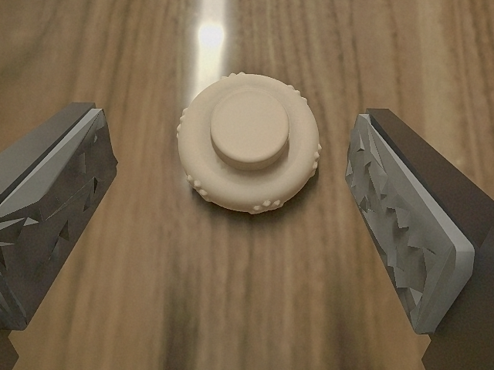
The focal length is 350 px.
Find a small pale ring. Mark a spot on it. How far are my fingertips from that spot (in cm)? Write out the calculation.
Where the fingertips would meet: pixel (231, 144), depth ≈ 7.2 cm
Small pale ring: pixel (225, 159), depth ≈ 11.4 cm
Ahead = object depth − fingertip depth = 11.4 − 7.2 = 4.2 cm
Right of the fingertips ≈ -0.4 cm
Down from the fingertips ≈ 0.0 cm
Total distance = √(ahead² + right² + down²) = √(4.2² + (-0.4)² + 0.0²) = 4.2 cm
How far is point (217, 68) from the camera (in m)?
0.145
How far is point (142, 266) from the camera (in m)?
0.128
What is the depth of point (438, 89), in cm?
14.4
